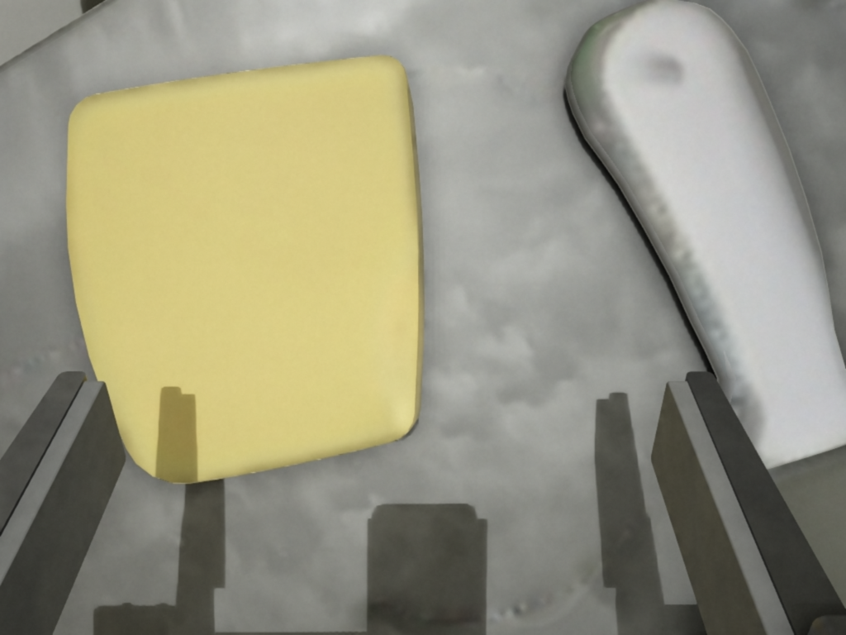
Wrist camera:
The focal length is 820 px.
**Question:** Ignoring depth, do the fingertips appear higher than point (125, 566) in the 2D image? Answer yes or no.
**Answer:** Yes.

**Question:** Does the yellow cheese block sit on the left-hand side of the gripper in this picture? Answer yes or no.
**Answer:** Yes

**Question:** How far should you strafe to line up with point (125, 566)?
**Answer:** The arm's lateral step to align the jaws with point (125, 566) is 6.8 centimeters left.

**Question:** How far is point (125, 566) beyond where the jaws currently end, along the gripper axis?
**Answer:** Only counting the approach direction, point (125, 566) is forward of the fingertip plane by 3.2 centimeters.

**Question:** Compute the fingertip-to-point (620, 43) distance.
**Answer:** The separation between the fingertips and point (620, 43) measures 11.0 centimeters.

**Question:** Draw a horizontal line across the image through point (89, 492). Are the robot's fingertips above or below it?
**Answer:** The robot's fingertips appear above point (89, 492) in the image.

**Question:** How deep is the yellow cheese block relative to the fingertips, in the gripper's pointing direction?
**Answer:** Measured along the approach axis, the fingertips are short of the yellow cheese block by 5.5 centimeters.

